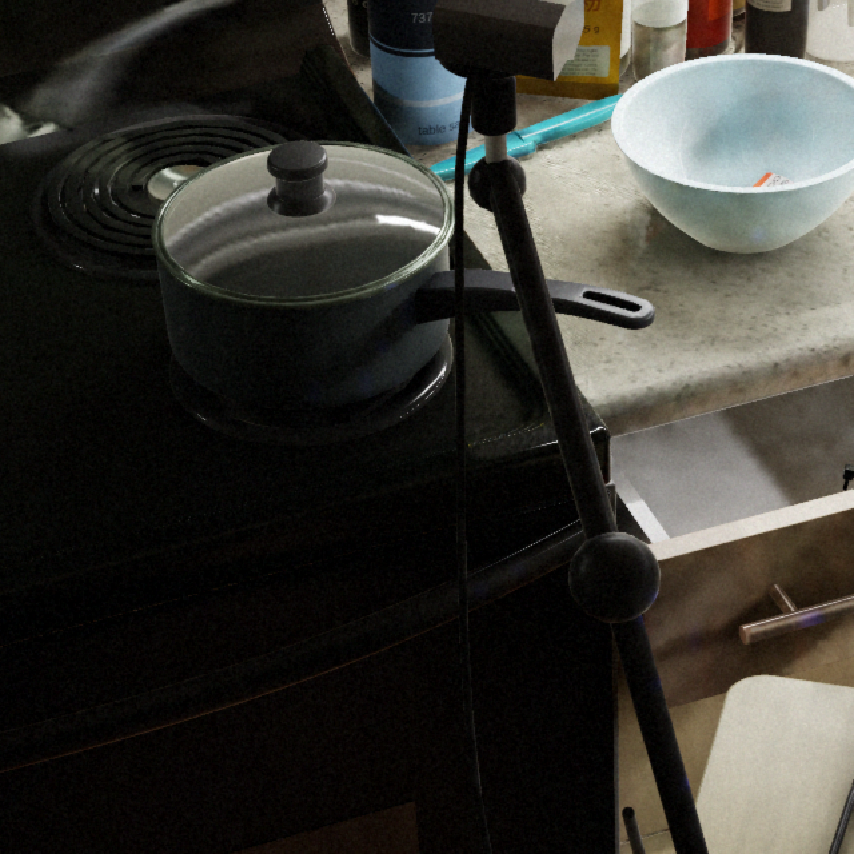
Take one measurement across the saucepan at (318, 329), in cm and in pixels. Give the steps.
Real size ≈ 17.7 cm
Edges: (168, 336), (449, 323)
Size in pixels = √((449 − 168)² + (336 − 323)²) = 281 px
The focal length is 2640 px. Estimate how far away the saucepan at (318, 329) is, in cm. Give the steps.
Distance = focal length × real size / size in pixels = 2640 × 17.7 / 281 = 166.3 cm
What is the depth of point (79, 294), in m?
1.802
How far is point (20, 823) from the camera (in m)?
1.650
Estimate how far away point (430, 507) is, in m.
1.594
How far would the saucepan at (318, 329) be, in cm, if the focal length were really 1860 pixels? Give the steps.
Distance = focal length × real size / size in pixels = 1860 × 17.7 / 281 = 117.2 cm
